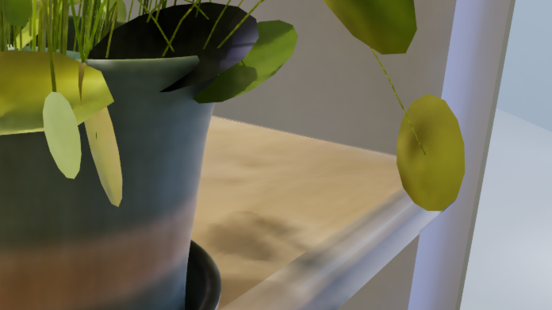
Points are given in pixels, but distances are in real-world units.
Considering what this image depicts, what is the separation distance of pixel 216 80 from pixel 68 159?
0.113m

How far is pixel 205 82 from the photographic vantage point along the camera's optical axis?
0.191 m

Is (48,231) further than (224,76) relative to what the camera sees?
No

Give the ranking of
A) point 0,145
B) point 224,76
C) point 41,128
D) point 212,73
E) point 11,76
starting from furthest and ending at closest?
point 224,76, point 212,73, point 0,145, point 11,76, point 41,128

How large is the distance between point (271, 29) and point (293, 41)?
20 millimetres

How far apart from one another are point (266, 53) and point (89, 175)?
0.065 m

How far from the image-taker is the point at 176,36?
0.197 meters

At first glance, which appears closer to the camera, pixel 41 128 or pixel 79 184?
pixel 41 128

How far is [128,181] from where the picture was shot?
0.580 feet

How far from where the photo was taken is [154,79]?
16.8cm

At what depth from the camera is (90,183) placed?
169 millimetres

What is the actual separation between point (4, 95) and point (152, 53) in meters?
0.086

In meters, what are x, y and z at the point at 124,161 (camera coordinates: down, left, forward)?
(0.002, 0.040, 0.173)

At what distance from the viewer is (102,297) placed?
0.602 feet

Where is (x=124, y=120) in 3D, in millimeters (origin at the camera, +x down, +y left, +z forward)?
(-9, 38, 168)

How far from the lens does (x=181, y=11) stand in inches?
8.05

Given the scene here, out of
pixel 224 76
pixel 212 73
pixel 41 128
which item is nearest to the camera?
pixel 41 128

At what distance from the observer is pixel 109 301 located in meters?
0.186

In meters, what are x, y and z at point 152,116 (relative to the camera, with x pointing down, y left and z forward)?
(-0.010, 0.032, 0.174)

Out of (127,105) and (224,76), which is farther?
(224,76)

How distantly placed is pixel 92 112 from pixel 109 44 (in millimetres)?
99

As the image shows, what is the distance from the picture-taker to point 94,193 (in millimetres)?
171

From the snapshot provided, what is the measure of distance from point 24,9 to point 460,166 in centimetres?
16.4
